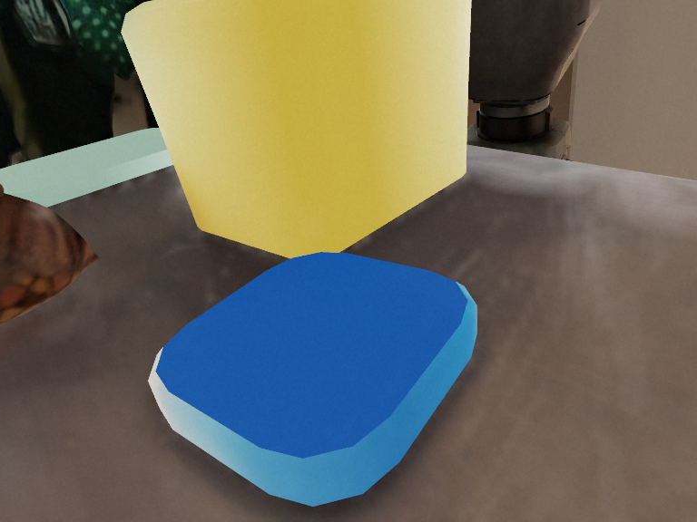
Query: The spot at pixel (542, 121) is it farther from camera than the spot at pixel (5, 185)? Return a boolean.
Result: true
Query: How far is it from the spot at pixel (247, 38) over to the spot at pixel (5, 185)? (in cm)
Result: 38.5 centimeters
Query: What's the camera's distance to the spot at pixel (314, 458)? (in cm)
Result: 13.9 centimeters
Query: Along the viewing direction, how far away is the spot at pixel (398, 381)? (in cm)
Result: 15.9 centimeters
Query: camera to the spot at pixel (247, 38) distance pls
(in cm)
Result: 21.5 centimeters
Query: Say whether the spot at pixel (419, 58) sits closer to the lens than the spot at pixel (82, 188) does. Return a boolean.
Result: true
